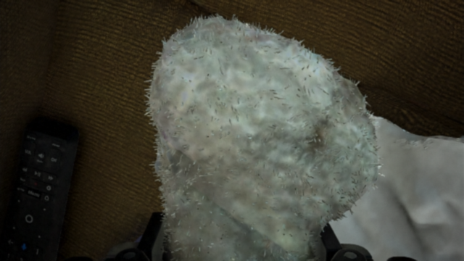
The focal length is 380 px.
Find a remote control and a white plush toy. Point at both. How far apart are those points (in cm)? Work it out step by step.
Remote control: at (38, 209), depth ~ 33.1 cm
White plush toy: at (272, 108), depth ~ 14.5 cm
Gap in the image plane ~ 20.2 cm
Depth gap = 33.1 - 14.5 = 18.6 cm
Distance = sqrt(gap in the image plane**2 + depth gap**2) = sqrt(20.2**2 + 18.6**2) = 27.5 cm
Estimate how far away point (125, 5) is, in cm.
33.4
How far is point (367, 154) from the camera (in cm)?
16.8
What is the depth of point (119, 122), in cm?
33.1
